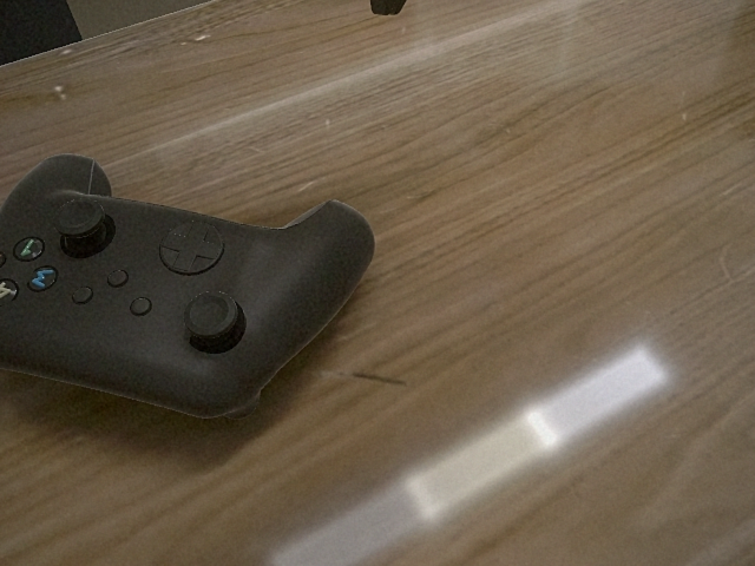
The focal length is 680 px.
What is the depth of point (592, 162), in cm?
33.7
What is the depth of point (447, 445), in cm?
25.3
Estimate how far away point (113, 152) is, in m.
0.34
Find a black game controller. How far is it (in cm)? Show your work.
Position in the image: (210, 290)
Edge pixels: (156, 405), (190, 211)
Size in pixels = √((190 − 156)² + (405 − 211)²) = 197 px
True size ≈ 7.4 cm
Distance from the camera = focal length × true size / size in pixels = 680 × 7.4 / 197 = 25.5 cm
